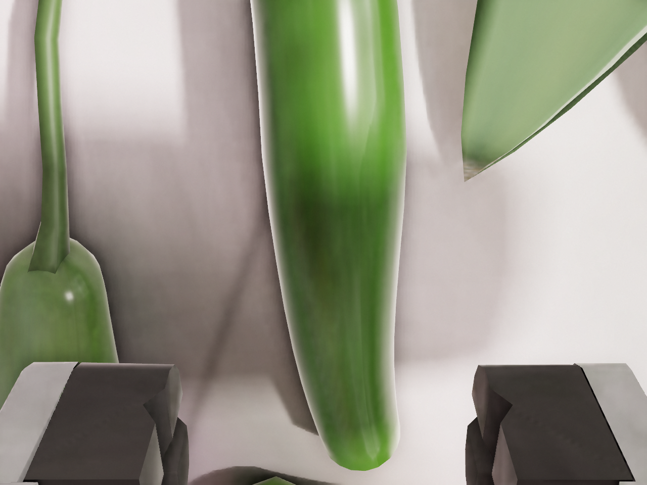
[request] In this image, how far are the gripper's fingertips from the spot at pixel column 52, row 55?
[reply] 5.1 centimetres
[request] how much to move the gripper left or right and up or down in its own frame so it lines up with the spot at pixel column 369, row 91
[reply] right: 0.5 centimetres; up: 3.0 centimetres
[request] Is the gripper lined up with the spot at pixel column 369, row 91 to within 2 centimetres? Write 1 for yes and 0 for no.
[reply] 0
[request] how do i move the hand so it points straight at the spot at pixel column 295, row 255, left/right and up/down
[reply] left: 0.4 centimetres; up: 1.0 centimetres
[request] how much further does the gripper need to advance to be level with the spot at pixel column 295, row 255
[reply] 1.5 centimetres
